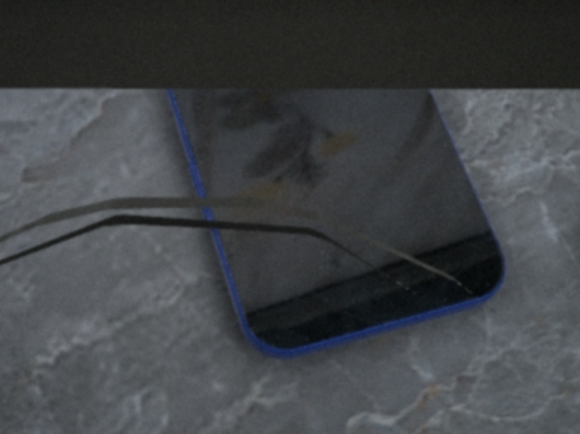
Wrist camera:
### Which lies at a shorter distance from the camera: the spot at (389, 416) or the spot at (503, 133)?
The spot at (389, 416).

### What depth does the camera see the spot at (338, 237) at, in centimeters?
23.4 cm.

### Tell me the distance from the viewpoint to the spot at (14, 388). Report lengths in centimeters.
21.9 cm.

